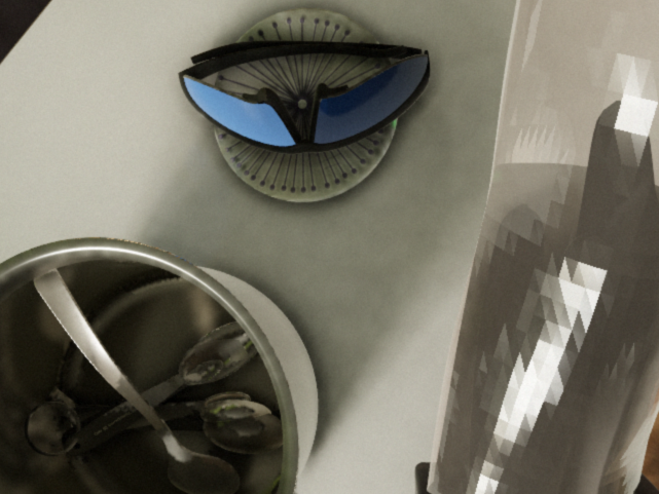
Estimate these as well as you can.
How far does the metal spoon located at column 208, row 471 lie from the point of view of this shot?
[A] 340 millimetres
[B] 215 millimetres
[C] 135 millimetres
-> [A] 340 millimetres
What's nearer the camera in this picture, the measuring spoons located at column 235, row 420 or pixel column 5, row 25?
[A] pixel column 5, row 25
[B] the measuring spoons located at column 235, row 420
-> [B] the measuring spoons located at column 235, row 420
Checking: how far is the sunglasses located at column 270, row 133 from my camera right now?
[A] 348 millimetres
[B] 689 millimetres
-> [A] 348 millimetres
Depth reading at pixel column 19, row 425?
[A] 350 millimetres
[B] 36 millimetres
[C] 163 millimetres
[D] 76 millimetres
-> [A] 350 millimetres
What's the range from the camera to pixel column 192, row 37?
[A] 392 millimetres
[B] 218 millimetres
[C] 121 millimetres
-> [A] 392 millimetres
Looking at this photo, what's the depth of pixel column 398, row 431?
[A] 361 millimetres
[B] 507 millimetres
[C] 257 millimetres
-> [A] 361 millimetres
